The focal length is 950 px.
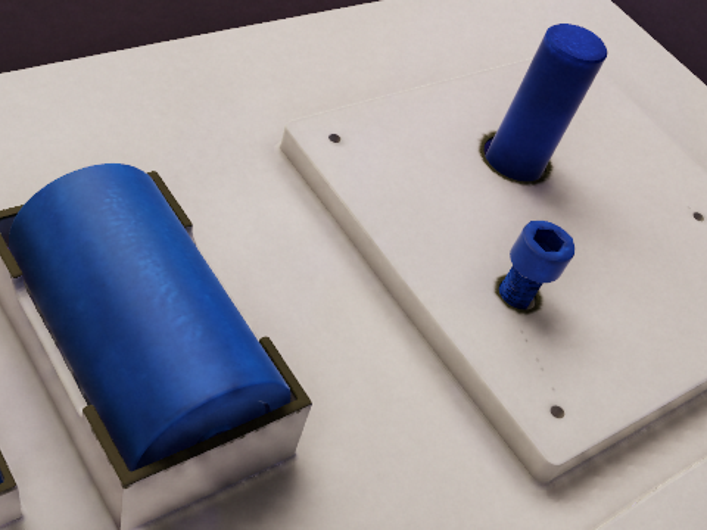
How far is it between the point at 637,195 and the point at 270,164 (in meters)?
0.101

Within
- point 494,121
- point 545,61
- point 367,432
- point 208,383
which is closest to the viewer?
point 208,383

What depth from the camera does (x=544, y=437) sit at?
0.202 metres

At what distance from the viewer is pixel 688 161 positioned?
279mm

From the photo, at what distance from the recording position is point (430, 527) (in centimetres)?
19.2

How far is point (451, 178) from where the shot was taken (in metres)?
0.248

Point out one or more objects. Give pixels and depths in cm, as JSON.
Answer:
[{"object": "small blue fastener", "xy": [538, 253], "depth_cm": 20.9}, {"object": "blue cylinder", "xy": [520, 153], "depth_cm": 24.8}]

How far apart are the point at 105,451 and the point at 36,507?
0.076 feet

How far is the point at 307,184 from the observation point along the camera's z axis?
24.5cm

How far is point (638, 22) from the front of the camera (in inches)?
13.94

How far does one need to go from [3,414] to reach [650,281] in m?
0.156

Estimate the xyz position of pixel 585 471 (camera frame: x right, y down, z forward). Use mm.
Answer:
(51, 45, 210)

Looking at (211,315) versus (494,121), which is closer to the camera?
(211,315)

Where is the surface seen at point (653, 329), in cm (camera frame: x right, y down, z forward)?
(7.2, 1.5, 23.1)

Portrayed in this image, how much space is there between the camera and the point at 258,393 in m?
0.169

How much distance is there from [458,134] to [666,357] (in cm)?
8.1

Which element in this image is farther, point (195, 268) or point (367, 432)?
point (367, 432)

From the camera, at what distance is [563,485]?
8.12 inches
